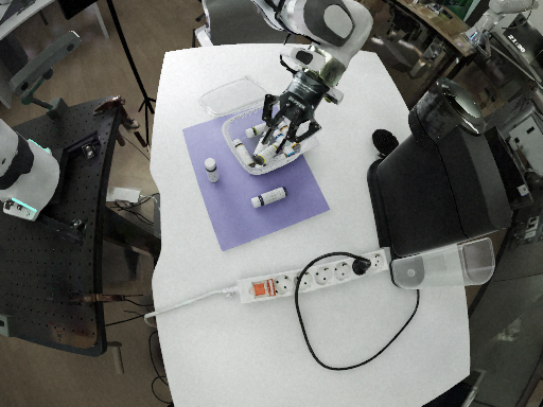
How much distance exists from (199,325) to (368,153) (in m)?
0.588

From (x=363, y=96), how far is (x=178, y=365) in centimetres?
87.7

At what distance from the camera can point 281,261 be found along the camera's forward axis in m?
0.500

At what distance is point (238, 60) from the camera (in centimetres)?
67.8

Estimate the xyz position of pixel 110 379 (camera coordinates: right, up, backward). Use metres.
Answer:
(-0.891, -0.979, -0.888)

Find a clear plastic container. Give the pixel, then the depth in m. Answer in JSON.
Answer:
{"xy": [222, 104], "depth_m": 0.568}

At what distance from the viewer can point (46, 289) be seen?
0.366 m

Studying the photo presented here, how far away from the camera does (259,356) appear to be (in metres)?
0.430

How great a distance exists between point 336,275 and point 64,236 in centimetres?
59.2

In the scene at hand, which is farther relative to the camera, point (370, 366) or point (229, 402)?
point (370, 366)

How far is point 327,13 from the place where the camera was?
0.295m

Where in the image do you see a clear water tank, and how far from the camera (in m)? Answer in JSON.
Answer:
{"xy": [431, 270], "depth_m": 0.378}

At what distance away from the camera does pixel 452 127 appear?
0.314 meters

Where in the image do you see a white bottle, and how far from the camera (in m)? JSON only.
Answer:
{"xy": [262, 155], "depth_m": 0.517}

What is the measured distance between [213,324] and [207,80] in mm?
645

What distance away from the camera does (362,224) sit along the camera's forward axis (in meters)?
0.547

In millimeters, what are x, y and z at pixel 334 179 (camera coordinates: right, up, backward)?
(153, 58, -576)

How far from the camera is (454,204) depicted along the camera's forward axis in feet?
1.082

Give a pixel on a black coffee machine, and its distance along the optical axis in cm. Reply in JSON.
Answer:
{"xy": [430, 169], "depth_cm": 38.6}

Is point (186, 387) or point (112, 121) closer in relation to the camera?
point (186, 387)
